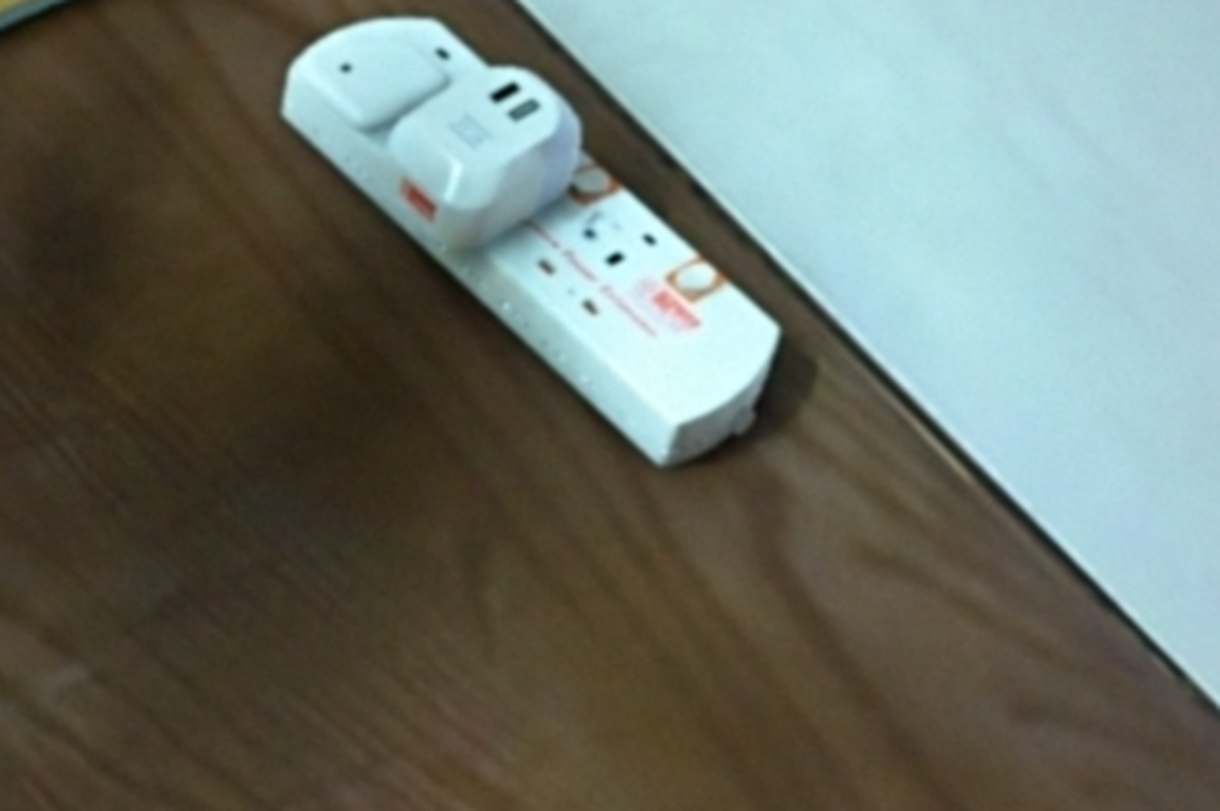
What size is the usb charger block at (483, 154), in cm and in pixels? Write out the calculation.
True size ≈ 6.7 cm
Opposite edges: (400, 210), (564, 101)
Apparent size = √((564 - 400)² + (210 - 101)²) = 197 px
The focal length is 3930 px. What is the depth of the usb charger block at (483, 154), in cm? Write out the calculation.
Depth = focal length × true size / apparent size = 3930 × 6.7 / 197 = 133.7 cm
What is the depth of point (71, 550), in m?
1.27
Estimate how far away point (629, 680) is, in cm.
127.4
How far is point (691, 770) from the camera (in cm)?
125.6
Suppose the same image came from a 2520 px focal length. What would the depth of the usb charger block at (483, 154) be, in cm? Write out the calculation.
Depth = focal length × true size / apparent size = 2520 × 6.7 / 197 = 85.7 cm
